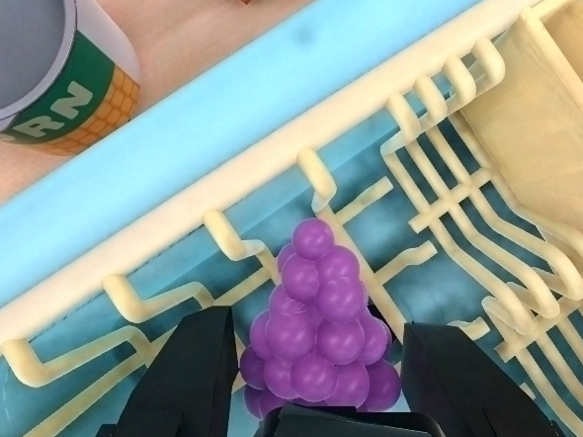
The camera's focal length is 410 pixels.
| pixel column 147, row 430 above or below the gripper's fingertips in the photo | Below. |
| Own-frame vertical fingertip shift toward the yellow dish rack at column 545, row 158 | Up. |
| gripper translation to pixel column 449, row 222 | Right 4.8 centimetres, up 2.3 centimetres and forward 3.6 centimetres. |
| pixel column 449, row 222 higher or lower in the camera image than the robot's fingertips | Higher. |
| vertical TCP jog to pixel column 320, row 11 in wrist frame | Up 8.9 centimetres. |
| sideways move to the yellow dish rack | Right 5.9 centimetres. |
